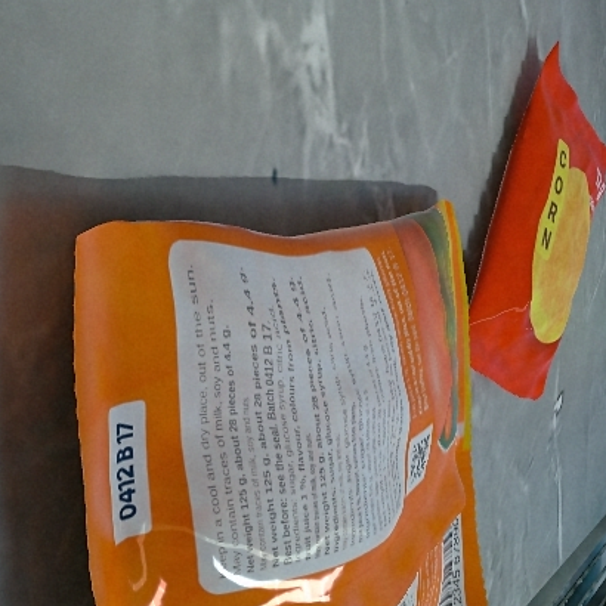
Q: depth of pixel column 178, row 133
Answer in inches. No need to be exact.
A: 6 in
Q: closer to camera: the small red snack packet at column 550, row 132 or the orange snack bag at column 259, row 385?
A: The orange snack bag
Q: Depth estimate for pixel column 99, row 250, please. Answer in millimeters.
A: 123 mm
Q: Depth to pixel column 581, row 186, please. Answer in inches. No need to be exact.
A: 12 in
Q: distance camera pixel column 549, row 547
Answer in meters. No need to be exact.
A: 0.52 m
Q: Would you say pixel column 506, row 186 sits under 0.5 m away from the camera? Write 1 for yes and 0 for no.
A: 1
